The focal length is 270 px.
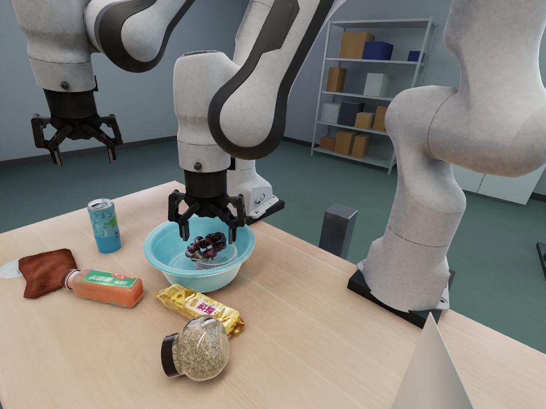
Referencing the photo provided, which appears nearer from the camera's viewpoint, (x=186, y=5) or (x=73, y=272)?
(x=186, y=5)

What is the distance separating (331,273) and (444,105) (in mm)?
402

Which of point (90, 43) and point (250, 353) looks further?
point (90, 43)

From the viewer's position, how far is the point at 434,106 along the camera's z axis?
412 mm

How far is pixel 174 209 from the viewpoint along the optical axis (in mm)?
517

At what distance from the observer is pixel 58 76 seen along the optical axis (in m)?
0.45

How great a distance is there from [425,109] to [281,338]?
440mm

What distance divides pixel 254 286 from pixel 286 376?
19.5 cm

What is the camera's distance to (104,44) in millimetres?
421

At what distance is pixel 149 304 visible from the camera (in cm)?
51.6

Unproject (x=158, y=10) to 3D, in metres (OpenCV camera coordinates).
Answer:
(-0.184, -0.311, 0.438)

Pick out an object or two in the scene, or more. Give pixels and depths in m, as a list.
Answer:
- gold snack package (176, 297): 0.494 m
- brown pouch (41, 283): 0.527 m
- round clear jar (205, 353): 0.360 m
- blue can (101, 226): 0.607 m
- dark purple grapes (200, 243): 0.559 m
- orange juice bottle (111, 293): 0.490 m

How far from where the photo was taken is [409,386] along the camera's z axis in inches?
12.21

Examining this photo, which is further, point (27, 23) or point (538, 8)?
point (27, 23)

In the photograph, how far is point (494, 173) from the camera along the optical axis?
368 millimetres

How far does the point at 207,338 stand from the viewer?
369mm

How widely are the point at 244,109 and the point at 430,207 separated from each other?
1.092ft

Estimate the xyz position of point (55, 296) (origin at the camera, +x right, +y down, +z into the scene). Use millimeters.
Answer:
(-410, 174, 515)
